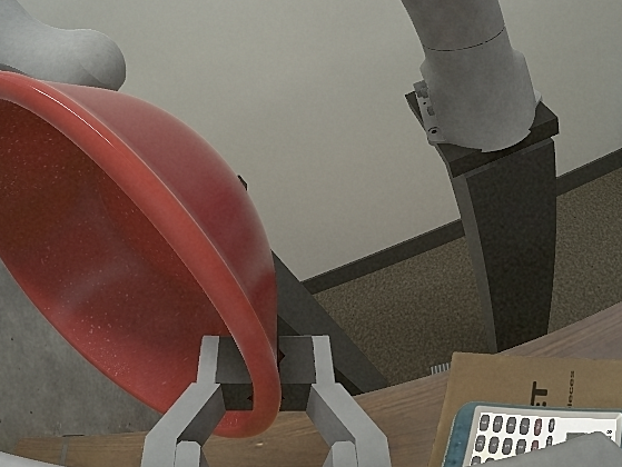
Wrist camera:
Quick one: depth of the surface at x=96, y=329? 17.6 cm
Between the red bowl at x=130, y=208 and the surface at x=179, y=459, what's the distance? 12.3 cm
Give the depth of the red bowl at x=130, y=208 relative to the camera. 16.5 cm
dist the surface at x=135, y=251 to the surface at x=457, y=71? 39.6 cm
Which of these two is further from the camera: the surface at x=457, y=71, the surface at x=257, y=302? the surface at x=457, y=71
Could you estimate how much farther the surface at x=129, y=459 is from the camera than the surface at x=135, y=251? 24.7 cm
depth check: the surface at x=462, y=61 beyond the surface at x=179, y=459? (yes/no) yes
I want to know how far the surface at x=462, y=61 is from the surface at x=96, y=329. 43.4 cm
